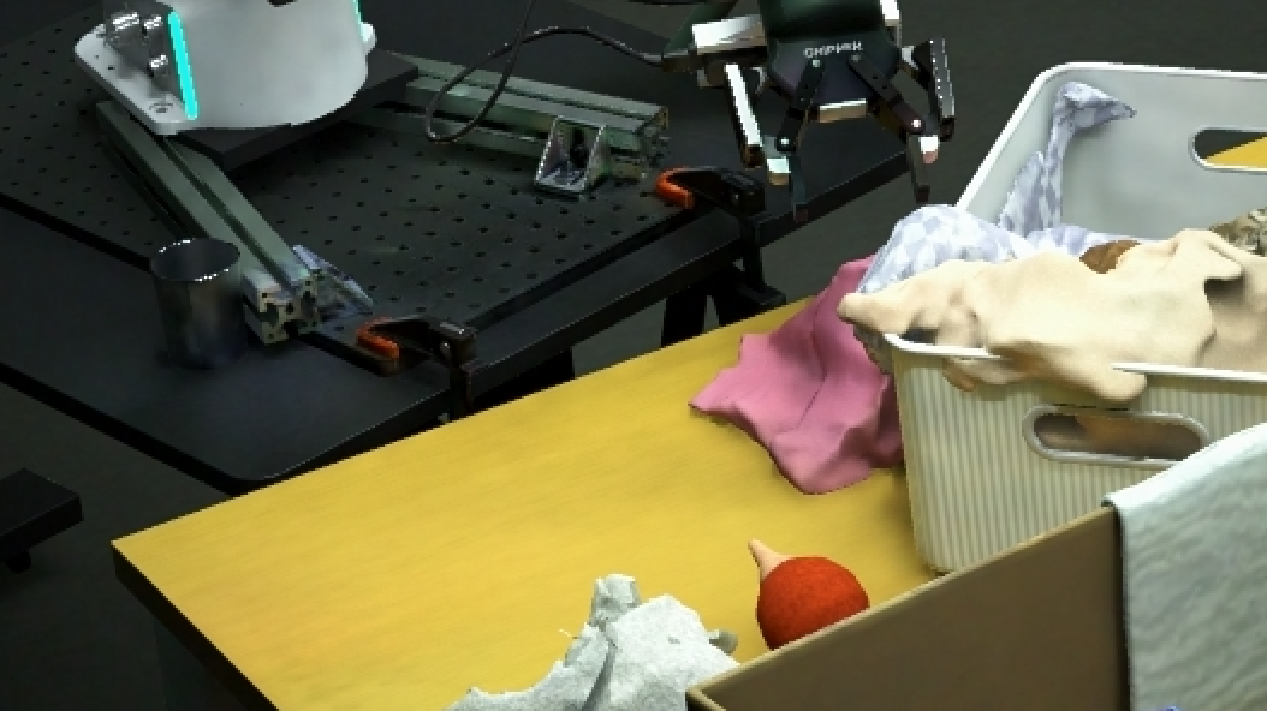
Q1. What size is the steel cup located at (210, 279) along its longest edge?
A1. 0.09 m.

Q2. The steel cup located at (210, 279) width?
A2. 0.05 m.

Q3. In terms of depth, which comes first from the camera: the white towel located at (1253, 572) or the steel cup located at (210, 279)?
A3. The white towel.

